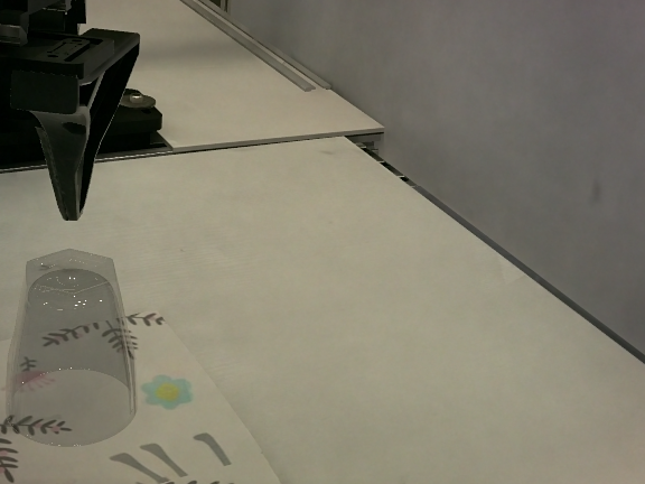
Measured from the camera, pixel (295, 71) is 975 mm away.
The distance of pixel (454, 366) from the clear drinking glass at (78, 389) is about 210 mm.
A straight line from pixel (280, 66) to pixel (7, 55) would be 671 mm long.
